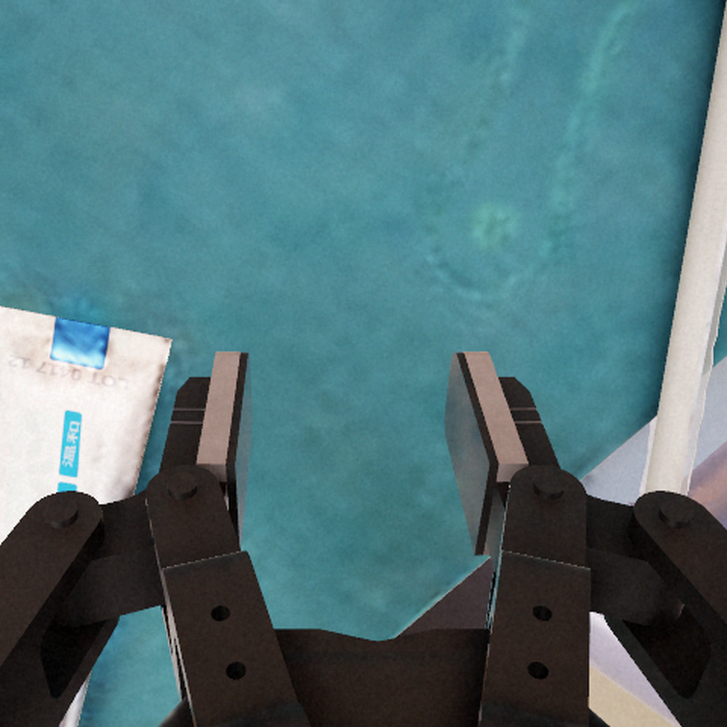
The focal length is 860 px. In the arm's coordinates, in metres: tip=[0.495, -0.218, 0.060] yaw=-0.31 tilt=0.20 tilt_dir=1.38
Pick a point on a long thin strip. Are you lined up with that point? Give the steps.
Long thin strip: pixel (694, 359)
Spot straight below the gripper: (340, 263)
Error right in the picture ≈ 0.109 m
Error up in the picture ≈ -0.027 m
Picture right, in the arm's axes = (cos(yaw), sin(yaw)) = (cos(-0.31), sin(-0.31)) = (0.952, -0.305)
Picture up, in the arm's axes = (-sin(yaw), cos(yaw)) = (0.305, 0.952)
Move = error right * picture right + error up * picture up = 0.109 * (0.952, -0.305) + (-0.027) * (0.305, 0.952) = (0.096, -0.059) m
Goal = tip + move = (0.495, -0.218) + (0.096, -0.059) = (0.591, -0.277) m
Length of the move = sqrt(0.096^2 + (-0.059)^2) = 0.113 m
Lined up (within 0.02 m)? 0.113 >= 0.02, so no
